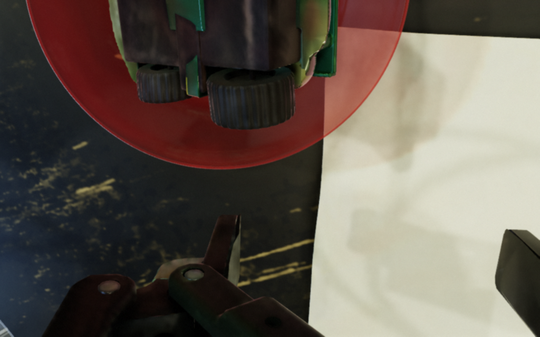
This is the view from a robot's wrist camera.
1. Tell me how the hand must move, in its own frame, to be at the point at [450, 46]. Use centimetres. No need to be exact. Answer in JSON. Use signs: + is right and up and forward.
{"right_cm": 4, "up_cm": 6, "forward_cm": 4}
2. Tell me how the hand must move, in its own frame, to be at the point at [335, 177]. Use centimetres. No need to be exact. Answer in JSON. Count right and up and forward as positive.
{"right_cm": -1, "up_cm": 1, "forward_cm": 4}
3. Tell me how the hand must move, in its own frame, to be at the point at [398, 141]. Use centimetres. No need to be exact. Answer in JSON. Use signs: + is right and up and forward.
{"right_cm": 2, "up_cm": 2, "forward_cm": 4}
